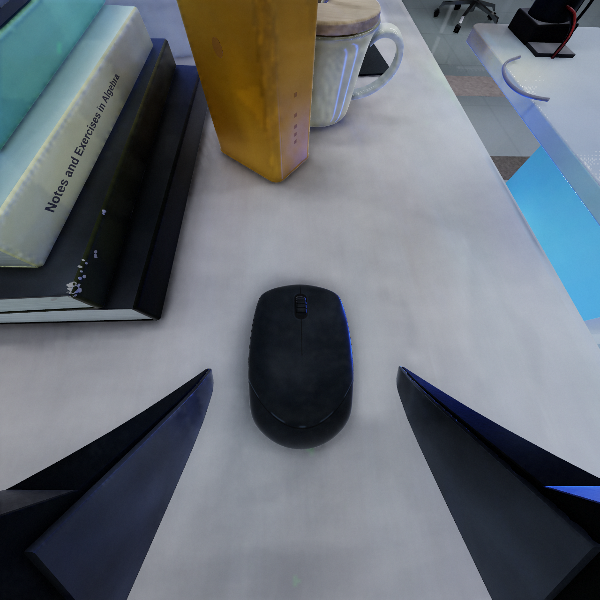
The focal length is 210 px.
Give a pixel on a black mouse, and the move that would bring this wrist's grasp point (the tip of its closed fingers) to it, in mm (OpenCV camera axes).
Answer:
[313, 406], offset (4, 14, 1)

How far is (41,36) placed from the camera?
5.18 inches

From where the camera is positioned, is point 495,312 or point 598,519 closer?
point 598,519

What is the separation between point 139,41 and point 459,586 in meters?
0.436

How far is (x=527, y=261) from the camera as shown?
0.599ft

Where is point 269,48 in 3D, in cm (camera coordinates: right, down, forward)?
(-1.8, -14.8, 12.4)

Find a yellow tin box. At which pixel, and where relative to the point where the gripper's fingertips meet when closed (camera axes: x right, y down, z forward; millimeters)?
(236, 70), offset (-46, -193, 41)

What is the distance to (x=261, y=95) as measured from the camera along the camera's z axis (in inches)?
5.72

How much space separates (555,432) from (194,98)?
1.307 ft

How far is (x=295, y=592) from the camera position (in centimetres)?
10.3

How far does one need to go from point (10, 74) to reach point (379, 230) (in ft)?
0.813

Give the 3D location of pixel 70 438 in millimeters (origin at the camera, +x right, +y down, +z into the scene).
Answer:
(-133, 80, 123)

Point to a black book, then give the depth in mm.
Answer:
(46,288), 108 mm

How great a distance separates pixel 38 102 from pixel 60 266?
10.5 cm

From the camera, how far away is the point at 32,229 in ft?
0.352

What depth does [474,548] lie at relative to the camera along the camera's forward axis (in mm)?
61

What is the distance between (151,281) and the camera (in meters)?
0.141

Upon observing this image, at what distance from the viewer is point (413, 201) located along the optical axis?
204 millimetres

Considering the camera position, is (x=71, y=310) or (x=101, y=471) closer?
(x=101, y=471)

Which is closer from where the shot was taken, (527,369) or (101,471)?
(101,471)
